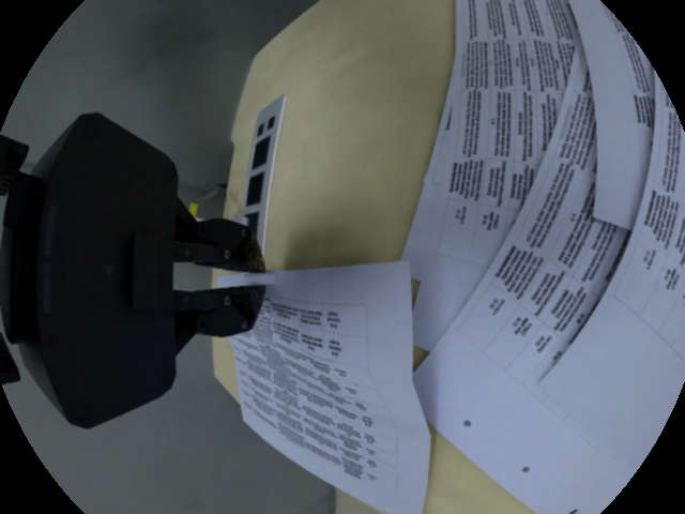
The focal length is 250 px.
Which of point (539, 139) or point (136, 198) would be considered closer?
point (136, 198)

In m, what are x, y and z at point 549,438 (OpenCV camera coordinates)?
(0.104, 0.091, 0.071)

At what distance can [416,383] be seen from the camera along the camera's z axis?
12.9cm

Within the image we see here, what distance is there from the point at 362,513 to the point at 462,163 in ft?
3.101

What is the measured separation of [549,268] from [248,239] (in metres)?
0.168

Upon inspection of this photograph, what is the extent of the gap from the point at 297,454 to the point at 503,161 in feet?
0.972

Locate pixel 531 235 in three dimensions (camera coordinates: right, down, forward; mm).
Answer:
(86, -10, 91)

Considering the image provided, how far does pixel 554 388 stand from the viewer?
2.95 inches

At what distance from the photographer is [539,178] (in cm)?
8.7

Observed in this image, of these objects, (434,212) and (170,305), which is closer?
(170,305)

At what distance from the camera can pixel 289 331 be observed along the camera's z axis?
163 mm

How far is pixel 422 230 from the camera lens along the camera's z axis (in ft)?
0.439

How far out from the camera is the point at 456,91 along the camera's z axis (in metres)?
0.116

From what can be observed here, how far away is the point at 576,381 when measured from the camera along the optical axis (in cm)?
6.8

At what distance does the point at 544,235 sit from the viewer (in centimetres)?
8.7

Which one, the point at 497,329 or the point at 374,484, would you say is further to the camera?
the point at 374,484

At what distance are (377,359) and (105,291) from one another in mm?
109

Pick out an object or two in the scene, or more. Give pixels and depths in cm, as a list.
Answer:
- silver power outlet strip (260,176): 26.4 cm
- printed sheet (345,375): 12.9 cm
